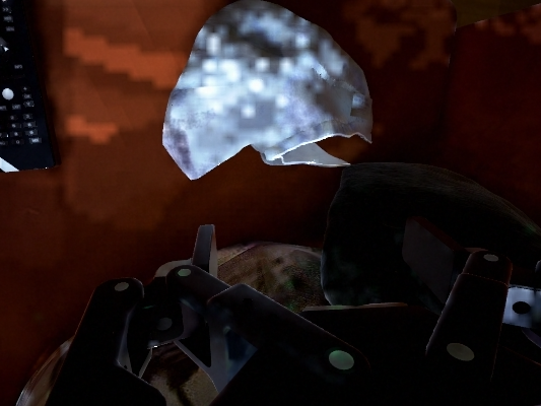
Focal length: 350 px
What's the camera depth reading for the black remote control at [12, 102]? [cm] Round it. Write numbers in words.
Thirty-one centimetres.

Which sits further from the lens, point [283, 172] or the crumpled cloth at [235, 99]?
Point [283, 172].

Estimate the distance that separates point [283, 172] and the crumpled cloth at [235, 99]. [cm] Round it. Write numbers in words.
Twelve centimetres.

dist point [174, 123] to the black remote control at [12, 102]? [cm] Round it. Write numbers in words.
Sixteen centimetres.

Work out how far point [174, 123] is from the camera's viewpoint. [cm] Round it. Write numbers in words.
Twenty-nine centimetres.

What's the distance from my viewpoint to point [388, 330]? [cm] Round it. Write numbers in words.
Nine centimetres.

